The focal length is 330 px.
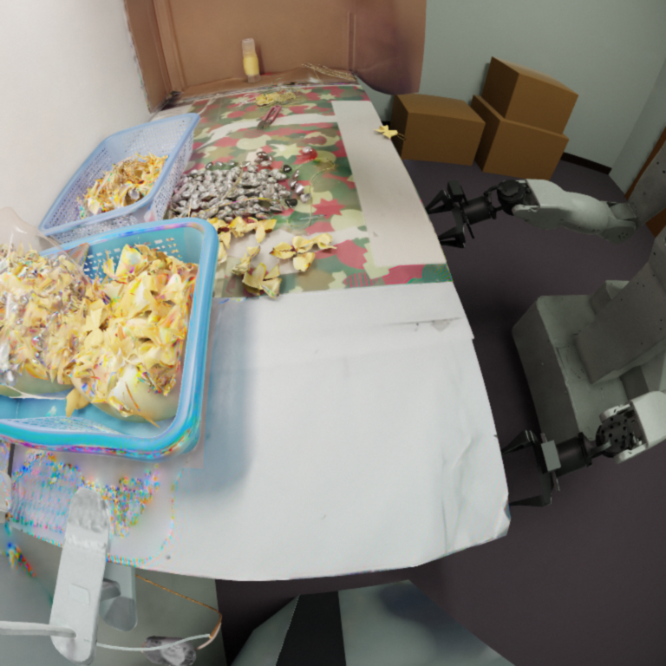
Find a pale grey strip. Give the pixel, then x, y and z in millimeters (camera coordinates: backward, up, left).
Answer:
[392,226], at (-362, 124, -69)

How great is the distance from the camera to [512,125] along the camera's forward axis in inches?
55.36

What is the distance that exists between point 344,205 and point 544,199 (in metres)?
0.518

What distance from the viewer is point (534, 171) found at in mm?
1671

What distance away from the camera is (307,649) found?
1.217 feet

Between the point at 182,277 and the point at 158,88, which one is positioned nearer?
the point at 182,277

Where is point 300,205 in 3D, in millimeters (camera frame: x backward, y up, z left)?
(-379, 156, 40)

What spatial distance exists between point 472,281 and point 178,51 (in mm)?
1318

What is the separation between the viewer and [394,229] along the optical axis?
0.360m

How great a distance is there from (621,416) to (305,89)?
90.1 centimetres

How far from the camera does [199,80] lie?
634mm

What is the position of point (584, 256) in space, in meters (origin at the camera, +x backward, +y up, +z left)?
(-1.403, 0.427, -1.401)

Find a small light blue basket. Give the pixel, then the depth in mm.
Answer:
[112,142], 418 mm

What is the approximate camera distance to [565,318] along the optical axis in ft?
2.929

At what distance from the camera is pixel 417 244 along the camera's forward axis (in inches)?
13.76

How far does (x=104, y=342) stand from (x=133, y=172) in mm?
296

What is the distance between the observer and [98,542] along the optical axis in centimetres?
18.3

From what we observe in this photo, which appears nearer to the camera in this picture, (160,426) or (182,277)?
(160,426)

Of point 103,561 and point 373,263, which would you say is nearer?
point 103,561
